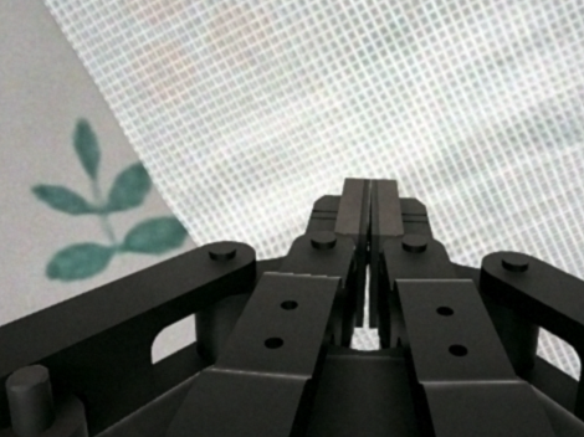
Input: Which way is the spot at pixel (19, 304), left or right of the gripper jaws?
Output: Left.
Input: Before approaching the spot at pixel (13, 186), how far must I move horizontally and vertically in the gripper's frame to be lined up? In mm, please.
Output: Left 125 millimetres, down 10 millimetres.
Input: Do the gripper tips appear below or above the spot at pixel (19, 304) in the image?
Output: Above.
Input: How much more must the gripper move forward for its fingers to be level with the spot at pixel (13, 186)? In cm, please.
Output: 5.1 centimetres.
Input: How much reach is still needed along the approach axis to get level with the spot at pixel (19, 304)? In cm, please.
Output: 5.1 centimetres.
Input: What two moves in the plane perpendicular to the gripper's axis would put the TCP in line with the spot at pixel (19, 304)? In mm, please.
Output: Left 130 millimetres, down 57 millimetres.
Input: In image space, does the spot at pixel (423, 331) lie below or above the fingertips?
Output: Below.
